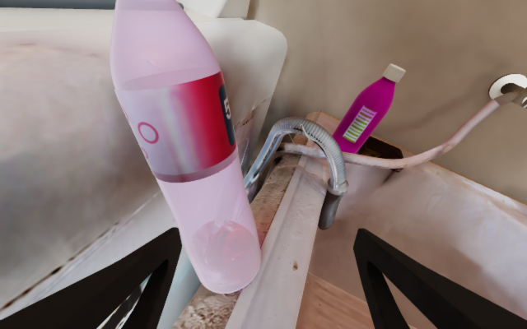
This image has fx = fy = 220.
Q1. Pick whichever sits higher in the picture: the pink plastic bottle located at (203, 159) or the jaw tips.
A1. The pink plastic bottle located at (203, 159) is higher in the picture.

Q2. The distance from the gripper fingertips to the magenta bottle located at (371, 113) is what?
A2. I estimate 36.7 centimeters.

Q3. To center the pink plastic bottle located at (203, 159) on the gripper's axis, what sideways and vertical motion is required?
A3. I'd say 3.8 centimeters left and 2.8 centimeters up.

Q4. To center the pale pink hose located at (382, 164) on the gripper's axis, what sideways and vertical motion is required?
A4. To center the pale pink hose located at (382, 164) on the tool axis, the gripper moves 20.3 centimeters right and 8.9 centimeters down.

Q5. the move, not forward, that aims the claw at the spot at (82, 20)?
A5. Move the gripper 15.7 centimeters left and 10.9 centimeters up.

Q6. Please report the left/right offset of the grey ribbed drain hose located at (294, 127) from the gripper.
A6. Estimate: 3.6 centimeters right.

